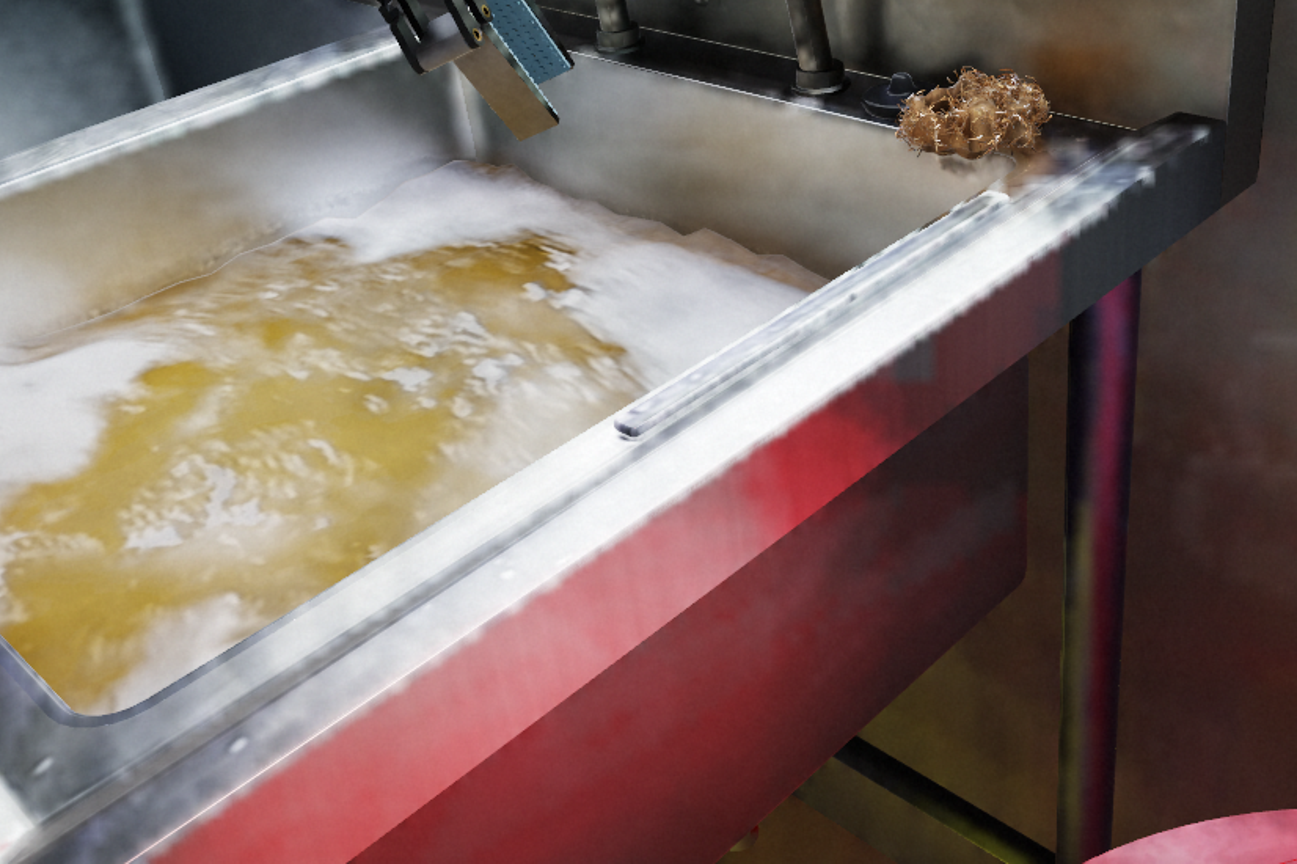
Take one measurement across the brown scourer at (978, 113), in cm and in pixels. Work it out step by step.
Real span: about 8.0 cm
Opposite edges: (899, 108), (1048, 118)
Span in the image = sqrt((1048 - 899)^2 + (118 - 108)^2) = 149 px
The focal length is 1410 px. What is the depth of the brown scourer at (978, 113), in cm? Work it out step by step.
Distance from the camera = focal length * real span / span in the image = 1410 * 8.0 / 149 = 75.7 cm
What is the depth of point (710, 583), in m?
0.52
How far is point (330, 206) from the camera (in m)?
1.03
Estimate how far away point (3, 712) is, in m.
0.45
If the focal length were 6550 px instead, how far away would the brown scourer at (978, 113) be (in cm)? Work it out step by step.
Distance from the camera = focal length * real span / span in the image = 6550 * 8.0 / 149 = 351.7 cm
